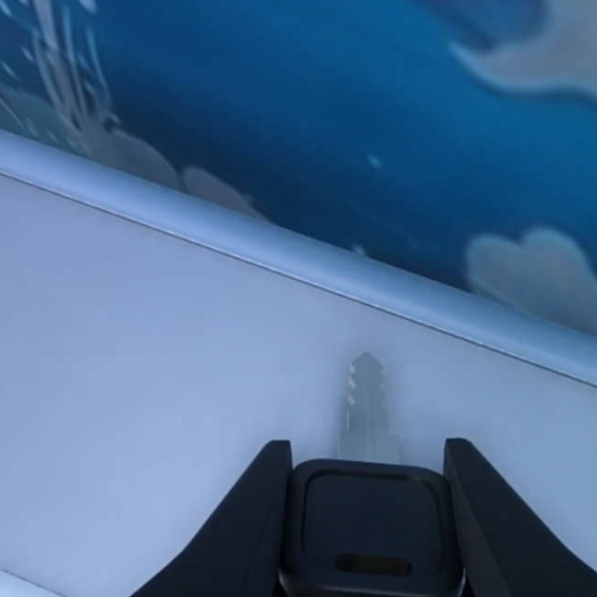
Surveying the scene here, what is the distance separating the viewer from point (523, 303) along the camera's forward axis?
8.37 inches

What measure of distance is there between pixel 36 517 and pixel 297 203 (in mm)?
139

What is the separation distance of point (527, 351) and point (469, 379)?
12mm

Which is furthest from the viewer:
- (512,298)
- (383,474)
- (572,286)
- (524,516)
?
(512,298)

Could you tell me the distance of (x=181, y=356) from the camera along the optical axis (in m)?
0.149

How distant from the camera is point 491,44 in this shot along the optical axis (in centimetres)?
15.9

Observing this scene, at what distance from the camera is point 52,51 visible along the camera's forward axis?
270 mm

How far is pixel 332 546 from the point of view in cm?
9.8

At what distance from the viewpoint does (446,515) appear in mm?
102

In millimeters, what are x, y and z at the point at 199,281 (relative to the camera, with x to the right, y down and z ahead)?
(-18, -3, 157)

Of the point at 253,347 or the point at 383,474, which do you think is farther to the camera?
the point at 253,347

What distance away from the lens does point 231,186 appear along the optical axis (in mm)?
265

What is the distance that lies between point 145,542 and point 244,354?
36 millimetres

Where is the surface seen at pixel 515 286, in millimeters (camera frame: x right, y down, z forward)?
(53, -3, 210)

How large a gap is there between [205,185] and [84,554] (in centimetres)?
16.2

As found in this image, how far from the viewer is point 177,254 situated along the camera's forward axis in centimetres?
15.9

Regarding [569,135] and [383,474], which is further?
[569,135]
